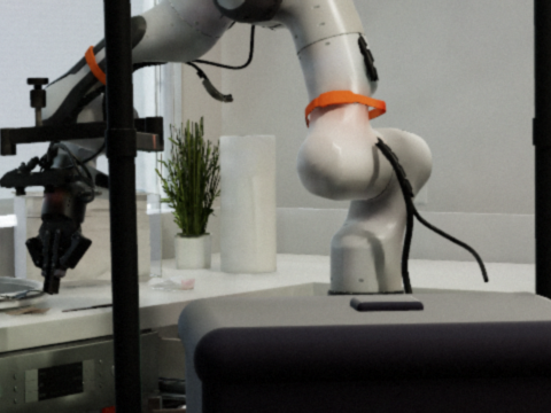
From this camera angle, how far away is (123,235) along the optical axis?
3.052m

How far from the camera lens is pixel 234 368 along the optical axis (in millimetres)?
2740

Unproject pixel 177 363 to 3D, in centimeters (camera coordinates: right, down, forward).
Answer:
(-17.2, 27.5, 387.4)

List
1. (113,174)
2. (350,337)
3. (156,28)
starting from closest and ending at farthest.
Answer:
1. (350,337)
2. (113,174)
3. (156,28)

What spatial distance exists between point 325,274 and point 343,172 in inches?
45.53

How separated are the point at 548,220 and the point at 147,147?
23.03 inches

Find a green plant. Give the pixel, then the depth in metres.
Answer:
(195, 241), 4.565 metres

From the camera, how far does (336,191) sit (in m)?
3.294

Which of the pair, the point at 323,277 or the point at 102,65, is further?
the point at 323,277

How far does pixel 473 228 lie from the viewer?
15.450ft

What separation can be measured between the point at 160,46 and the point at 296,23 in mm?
263

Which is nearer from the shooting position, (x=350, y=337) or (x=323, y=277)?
(x=350, y=337)

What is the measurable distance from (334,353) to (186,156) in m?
1.879

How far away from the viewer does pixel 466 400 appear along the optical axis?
277.9cm

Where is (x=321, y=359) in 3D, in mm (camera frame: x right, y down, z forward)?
(58, 191, 2749)

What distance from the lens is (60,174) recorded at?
3608mm

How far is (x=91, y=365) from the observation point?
12.009 feet

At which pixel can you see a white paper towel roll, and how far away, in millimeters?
(254, 164), 4432 millimeters

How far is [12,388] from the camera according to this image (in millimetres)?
3492
